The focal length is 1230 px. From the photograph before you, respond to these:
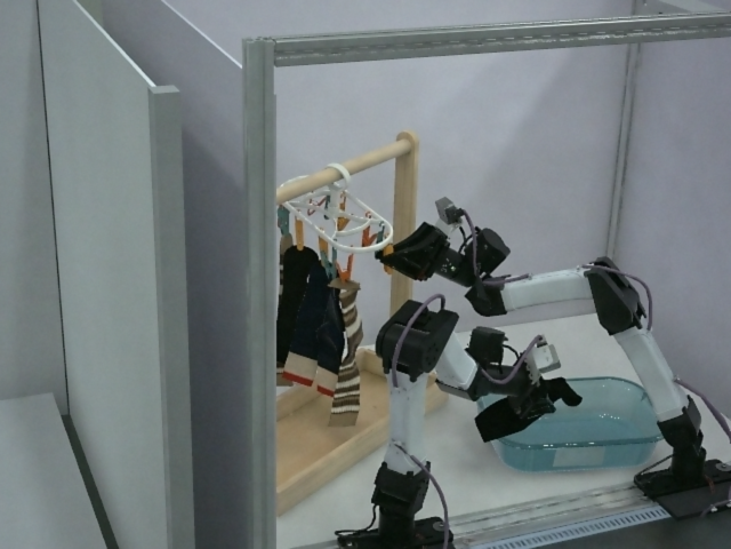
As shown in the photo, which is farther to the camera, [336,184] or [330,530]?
[336,184]

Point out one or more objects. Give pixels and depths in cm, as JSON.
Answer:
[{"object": "brown striped sock", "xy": [347, 379], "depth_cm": 238.5}, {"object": "white clip hanger", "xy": [287, 206], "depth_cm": 240.9}, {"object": "navy sock", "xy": [327, 343], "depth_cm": 239.8}]

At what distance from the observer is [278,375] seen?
2555 mm

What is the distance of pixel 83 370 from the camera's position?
2412 millimetres

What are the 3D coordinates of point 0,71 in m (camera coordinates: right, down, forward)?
(-0.704, -0.391, 2.380)

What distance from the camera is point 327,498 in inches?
91.97

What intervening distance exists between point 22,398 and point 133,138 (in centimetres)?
116.4

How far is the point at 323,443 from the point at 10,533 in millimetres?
637

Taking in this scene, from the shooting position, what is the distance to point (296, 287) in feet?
8.05

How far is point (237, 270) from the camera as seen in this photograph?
1.71 metres

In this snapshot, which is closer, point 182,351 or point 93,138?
point 182,351

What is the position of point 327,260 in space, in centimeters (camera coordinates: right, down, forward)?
(-7.2, -2.7, 233.3)

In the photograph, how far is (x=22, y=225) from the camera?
8.243 feet

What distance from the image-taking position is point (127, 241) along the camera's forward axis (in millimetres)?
1801

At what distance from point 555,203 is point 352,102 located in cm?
61.1

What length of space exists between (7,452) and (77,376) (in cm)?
20.1

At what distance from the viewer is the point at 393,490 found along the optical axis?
7.012 ft

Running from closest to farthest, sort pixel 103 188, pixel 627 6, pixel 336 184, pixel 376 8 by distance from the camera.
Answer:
1. pixel 103 188
2. pixel 336 184
3. pixel 376 8
4. pixel 627 6
